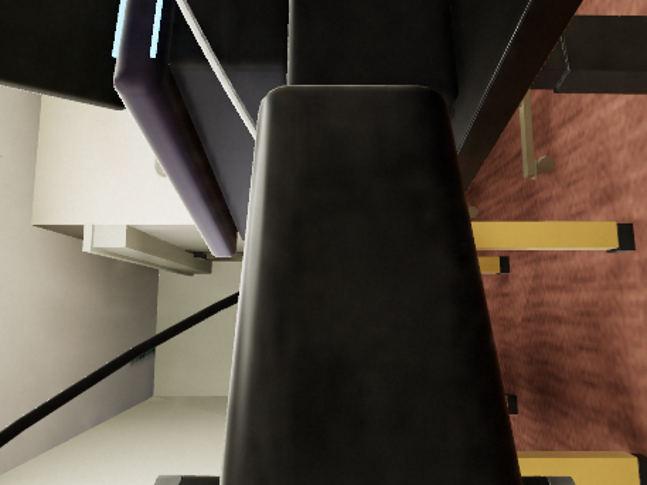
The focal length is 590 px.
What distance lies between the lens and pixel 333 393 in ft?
0.33

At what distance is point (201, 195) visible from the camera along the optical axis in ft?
1.38

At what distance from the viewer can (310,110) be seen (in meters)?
0.14

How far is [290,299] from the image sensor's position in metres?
0.11

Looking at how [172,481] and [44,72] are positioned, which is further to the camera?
[44,72]

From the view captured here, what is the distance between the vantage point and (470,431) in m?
0.10

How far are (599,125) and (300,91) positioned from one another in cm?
191.1

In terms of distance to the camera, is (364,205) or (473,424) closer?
(473,424)

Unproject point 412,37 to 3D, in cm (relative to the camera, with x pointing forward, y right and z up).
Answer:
(26.3, 4.1, 9.4)

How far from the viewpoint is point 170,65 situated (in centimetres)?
30.1

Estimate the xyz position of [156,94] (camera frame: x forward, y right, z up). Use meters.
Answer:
(0.295, -0.085, 0.076)

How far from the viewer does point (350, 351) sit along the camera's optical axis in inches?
4.12

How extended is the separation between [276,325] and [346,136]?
0.167 ft

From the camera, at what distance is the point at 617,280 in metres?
1.73

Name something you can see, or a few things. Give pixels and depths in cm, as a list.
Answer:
- black box (402, 313): 10.9 cm

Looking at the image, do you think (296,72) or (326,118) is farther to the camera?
(296,72)

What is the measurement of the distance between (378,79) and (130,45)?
0.13 metres

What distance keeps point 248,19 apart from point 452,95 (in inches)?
4.85
